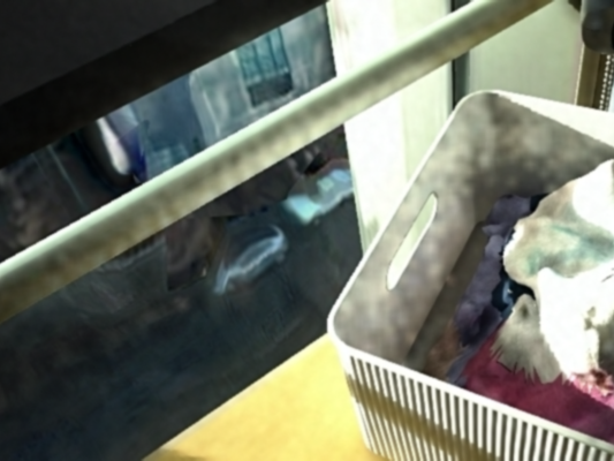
**what depth is the dark purple-grey cloth near [477, 318] at**
The depth is 62.1 cm.

**how far is the off-white cloth near [589, 217] from pixel [453, 55] in real life**
roughly 20.3 cm

**How far is the off-white cloth near [589, 217] from me, looking through this camera?**
It's about 58.8 cm away.

**From the camera, how far is the brownish cloth near [444, 347]?**
Roughly 65.6 cm.

**Now find how far the dark purple-grey cloth near [477, 318] is from the brownish cloth near [444, 347].**
I'd say 5.0 cm.

**how far away is pixel [506, 178] from the camera in this shot**
About 71.4 cm.

**Find the distance between pixel [545, 53] and the camera.**
About 82.8 cm from the camera.

**For pixel [453, 55] and pixel [584, 295], whose distance to the camera is larger?**
Pixel [453, 55] is more distant.

